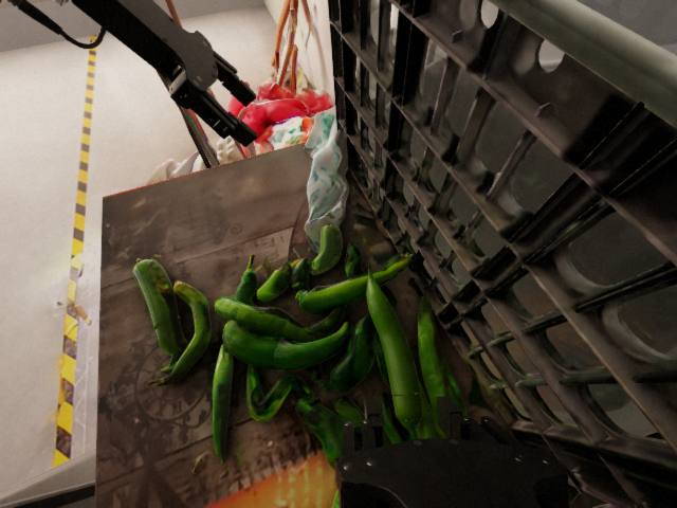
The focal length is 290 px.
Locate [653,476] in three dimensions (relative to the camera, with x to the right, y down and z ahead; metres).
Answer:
(0.143, 0.101, 0.130)

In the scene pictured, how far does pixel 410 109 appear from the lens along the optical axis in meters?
0.202

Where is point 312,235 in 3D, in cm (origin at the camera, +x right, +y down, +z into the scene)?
(-3.2, -2.3, 34.9)

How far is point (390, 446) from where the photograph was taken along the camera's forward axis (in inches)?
4.97

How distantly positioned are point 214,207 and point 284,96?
1446 millimetres

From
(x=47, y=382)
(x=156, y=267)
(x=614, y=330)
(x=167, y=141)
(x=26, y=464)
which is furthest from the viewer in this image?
(x=167, y=141)

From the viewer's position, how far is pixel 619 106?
0.089m

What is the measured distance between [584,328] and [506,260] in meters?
0.055

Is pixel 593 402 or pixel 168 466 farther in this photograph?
pixel 168 466

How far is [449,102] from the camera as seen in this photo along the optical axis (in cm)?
16.8

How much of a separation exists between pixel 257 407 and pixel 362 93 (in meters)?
0.306

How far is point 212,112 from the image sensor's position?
0.859ft

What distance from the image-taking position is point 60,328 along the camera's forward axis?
3.456 feet

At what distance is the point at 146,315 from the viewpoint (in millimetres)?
315

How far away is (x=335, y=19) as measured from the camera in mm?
269

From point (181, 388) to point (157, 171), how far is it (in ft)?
4.208

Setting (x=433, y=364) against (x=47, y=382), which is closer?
(x=433, y=364)

